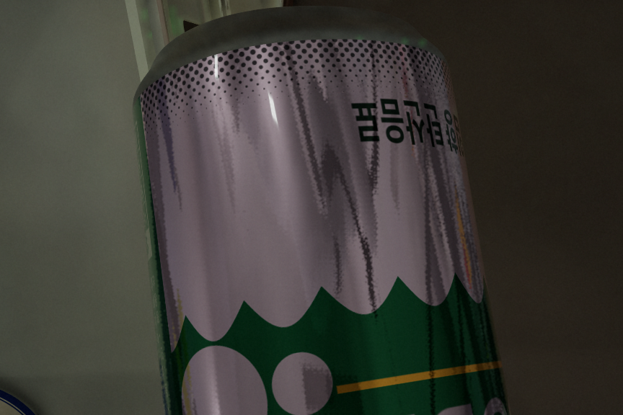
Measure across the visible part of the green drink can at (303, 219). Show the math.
Real span ~ 4.9 cm
Edge pixels: (144, 237), (472, 202)
Span in the image = sqrt((472 - 144)**2 + (237 - 202)**2) = 330 px
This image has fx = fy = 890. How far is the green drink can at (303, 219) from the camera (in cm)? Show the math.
Distance from the camera = focal length * real span / span in the image = 890 * 4.9 / 330 = 13.2 cm
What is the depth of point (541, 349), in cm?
55.6
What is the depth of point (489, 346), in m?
0.13
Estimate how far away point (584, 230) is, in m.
0.52
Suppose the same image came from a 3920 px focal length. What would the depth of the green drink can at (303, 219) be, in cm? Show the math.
Distance from the camera = focal length * real span / span in the image = 3920 * 4.9 / 330 = 58.2 cm
